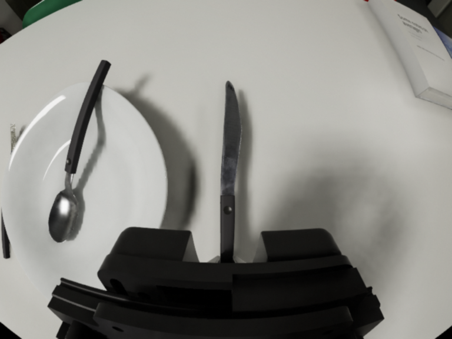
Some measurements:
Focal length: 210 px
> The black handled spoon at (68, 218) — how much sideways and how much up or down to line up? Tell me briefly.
You'd go 16.7 centimetres left and 0.9 centimetres up.
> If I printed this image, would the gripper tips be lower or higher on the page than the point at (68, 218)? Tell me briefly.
In the image, the gripper tips appear lower than the point at (68, 218).
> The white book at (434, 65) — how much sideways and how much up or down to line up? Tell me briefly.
You'd go 35.1 centimetres right and 20.6 centimetres up.
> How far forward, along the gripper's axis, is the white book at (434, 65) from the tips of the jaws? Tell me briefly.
Around 14.6 centimetres to go.
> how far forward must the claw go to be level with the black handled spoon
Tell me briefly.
The black handled spoon is 2.5 centimetres ahead.
